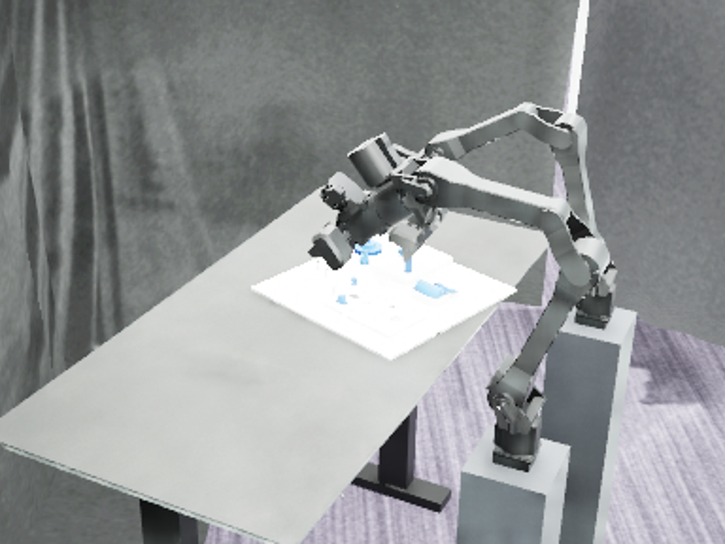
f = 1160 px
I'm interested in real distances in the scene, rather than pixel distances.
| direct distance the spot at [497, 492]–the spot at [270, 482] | 1 foot |
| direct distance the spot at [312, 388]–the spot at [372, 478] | 3 feet |
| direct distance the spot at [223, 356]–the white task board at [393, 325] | 1 foot |
